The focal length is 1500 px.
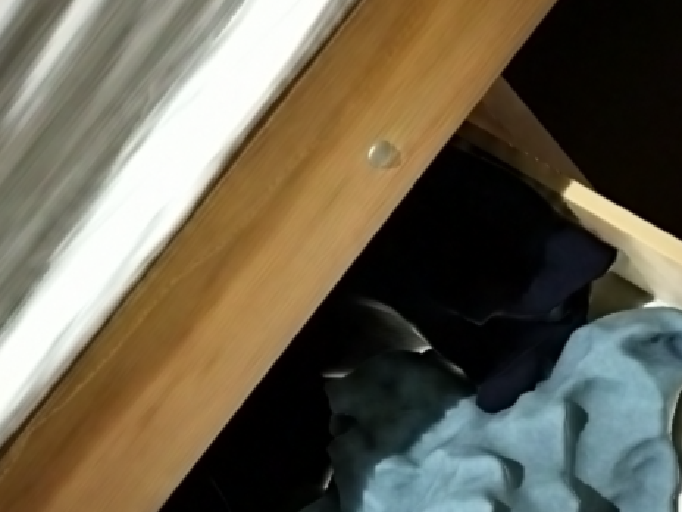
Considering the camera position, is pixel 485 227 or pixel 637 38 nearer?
pixel 485 227

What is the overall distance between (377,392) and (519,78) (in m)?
0.339

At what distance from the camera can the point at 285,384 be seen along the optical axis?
1.042 metres

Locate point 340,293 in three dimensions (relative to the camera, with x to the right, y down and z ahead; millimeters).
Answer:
(0, 25, 991)

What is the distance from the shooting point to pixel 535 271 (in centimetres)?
93.3

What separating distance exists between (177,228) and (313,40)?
4.18 inches

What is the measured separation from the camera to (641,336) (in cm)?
93.1

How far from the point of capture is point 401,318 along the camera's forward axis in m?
1.000

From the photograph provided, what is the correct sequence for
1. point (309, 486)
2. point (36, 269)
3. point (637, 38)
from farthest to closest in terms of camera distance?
point (637, 38), point (309, 486), point (36, 269)

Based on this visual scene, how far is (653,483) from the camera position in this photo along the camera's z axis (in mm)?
925

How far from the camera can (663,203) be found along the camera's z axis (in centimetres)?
141.9

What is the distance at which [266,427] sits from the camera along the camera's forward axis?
1.013 meters

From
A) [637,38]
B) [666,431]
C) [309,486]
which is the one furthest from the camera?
[637,38]

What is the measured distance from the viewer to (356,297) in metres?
0.991

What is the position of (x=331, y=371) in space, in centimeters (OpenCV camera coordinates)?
(-0.7, 8.2, 106.4)

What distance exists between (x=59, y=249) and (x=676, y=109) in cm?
76.8

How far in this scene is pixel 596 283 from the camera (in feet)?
3.352

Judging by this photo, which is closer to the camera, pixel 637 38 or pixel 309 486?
pixel 309 486

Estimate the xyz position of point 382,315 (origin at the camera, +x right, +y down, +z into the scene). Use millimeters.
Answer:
(28, 40, 1010)

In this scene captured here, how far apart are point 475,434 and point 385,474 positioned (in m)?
0.061

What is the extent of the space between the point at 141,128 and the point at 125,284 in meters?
0.072

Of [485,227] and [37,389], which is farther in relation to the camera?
[485,227]

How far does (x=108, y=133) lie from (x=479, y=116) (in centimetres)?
36.5
